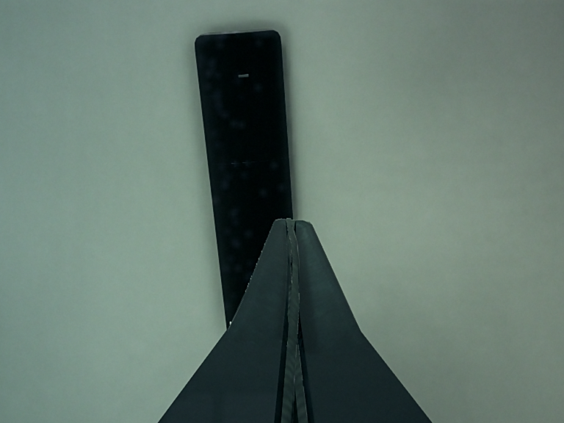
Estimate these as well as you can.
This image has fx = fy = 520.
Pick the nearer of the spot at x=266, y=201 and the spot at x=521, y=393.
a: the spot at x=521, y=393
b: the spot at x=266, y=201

b

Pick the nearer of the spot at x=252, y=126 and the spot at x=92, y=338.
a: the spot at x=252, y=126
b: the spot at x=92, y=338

a

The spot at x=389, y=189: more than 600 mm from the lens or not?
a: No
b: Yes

a

